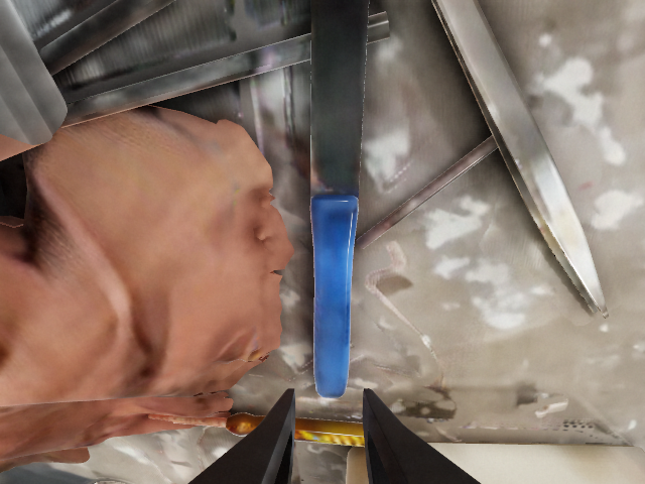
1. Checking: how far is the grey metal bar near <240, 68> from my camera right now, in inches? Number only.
4.0
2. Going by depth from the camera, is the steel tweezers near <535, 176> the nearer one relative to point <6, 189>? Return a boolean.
true
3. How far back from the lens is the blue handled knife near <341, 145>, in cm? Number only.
11.0
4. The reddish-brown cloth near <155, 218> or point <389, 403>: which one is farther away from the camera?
point <389, 403>
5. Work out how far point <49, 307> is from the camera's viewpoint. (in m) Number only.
0.105
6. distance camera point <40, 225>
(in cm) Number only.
11.2
